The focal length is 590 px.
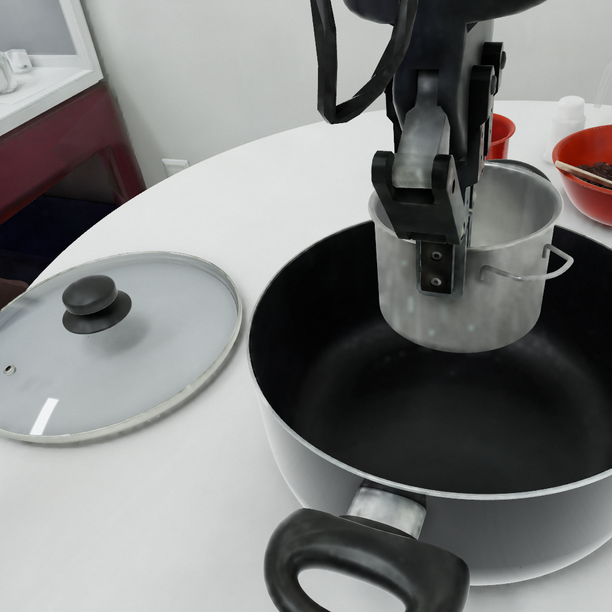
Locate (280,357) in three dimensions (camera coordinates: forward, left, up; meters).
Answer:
(0.419, 0.018, -0.037)

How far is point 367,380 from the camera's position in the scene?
17.83 inches

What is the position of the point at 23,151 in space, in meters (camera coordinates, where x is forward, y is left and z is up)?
(1.147, 0.552, 0.301)

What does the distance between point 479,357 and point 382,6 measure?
1.065ft

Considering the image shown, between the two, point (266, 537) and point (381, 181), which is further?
point (266, 537)

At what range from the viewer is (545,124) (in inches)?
30.67

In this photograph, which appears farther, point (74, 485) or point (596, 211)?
point (596, 211)

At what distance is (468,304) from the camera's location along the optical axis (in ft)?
0.936

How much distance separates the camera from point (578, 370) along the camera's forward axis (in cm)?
42.3

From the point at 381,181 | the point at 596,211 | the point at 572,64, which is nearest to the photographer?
the point at 381,181

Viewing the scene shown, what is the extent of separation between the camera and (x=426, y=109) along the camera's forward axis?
0.623 feet

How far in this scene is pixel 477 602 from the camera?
31.8cm

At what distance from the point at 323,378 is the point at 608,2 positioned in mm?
797

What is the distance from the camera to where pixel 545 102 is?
2.738 feet

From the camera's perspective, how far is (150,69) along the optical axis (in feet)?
4.181

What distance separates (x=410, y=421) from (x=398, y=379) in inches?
1.64
